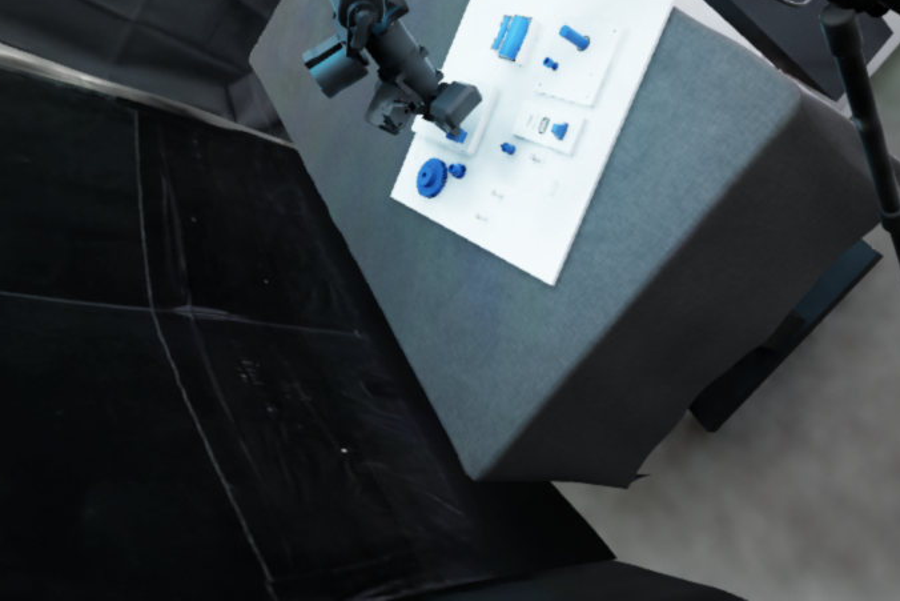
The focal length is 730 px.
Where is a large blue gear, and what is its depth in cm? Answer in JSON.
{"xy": [428, 187], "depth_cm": 110.6}
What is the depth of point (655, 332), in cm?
89.0
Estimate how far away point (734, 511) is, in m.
1.43
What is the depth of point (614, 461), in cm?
104.3
